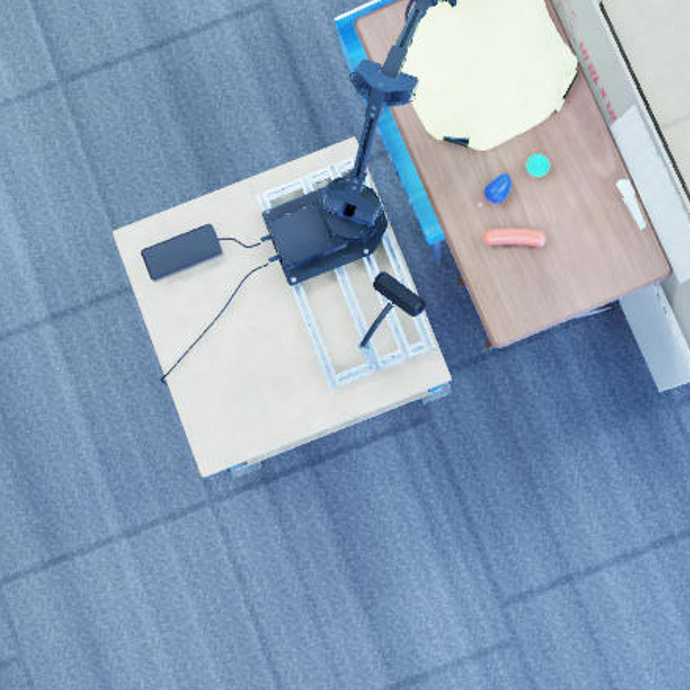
**camera to the whitish-grey panel near (635, 141) distance pls
Use feet. Return JSON.**
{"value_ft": 9.1}

**Work out how far the surface at (135, 345) is from the cardboard sheet near (607, 74). Use feet. Return JSON.**
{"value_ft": 4.2}

**Which is at a greater distance from the camera, the cardboard sheet near (607, 74) or the surface at (590, 432)? Return JSON.**
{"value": "surface at (590, 432)"}

**The surface at (319, 201) vs the surface at (383, 598), which is nearer the lens? Return JSON.**
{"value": "surface at (319, 201)"}

**Find the distance between the surface at (52, 2) and the camera. Use feet. Return JSON.**
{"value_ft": 11.8}

